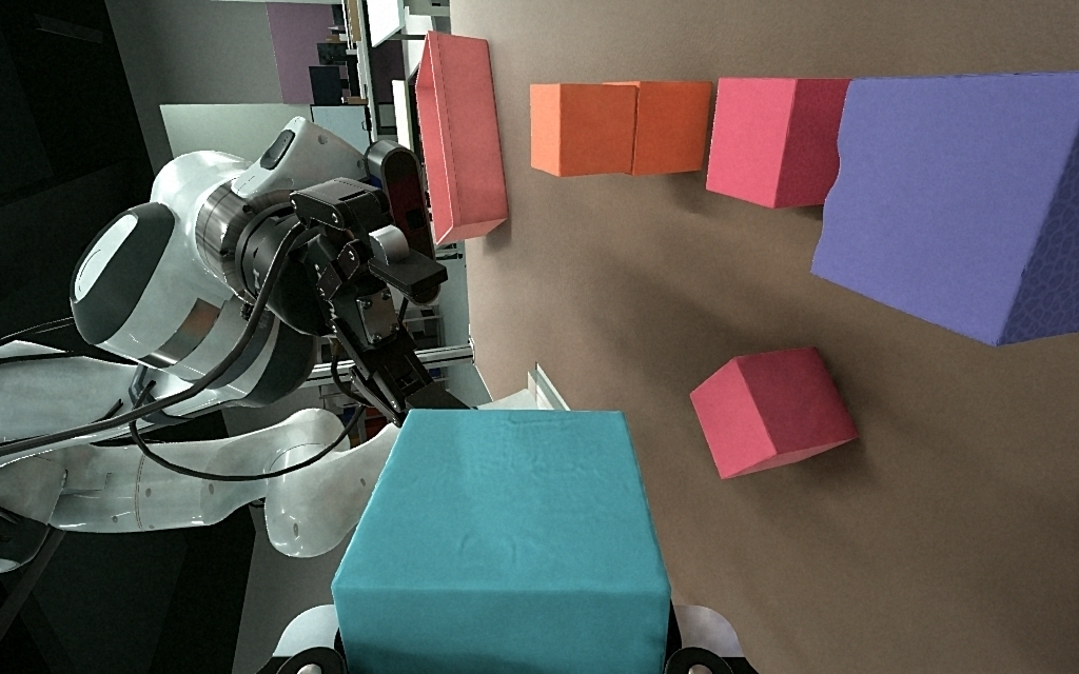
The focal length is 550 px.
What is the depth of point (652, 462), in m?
0.57
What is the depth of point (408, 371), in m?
0.34
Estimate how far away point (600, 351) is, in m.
0.66
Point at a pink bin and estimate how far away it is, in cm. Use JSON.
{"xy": [440, 97], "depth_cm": 91.3}
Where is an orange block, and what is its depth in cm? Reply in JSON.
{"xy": [586, 122], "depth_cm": 38.0}
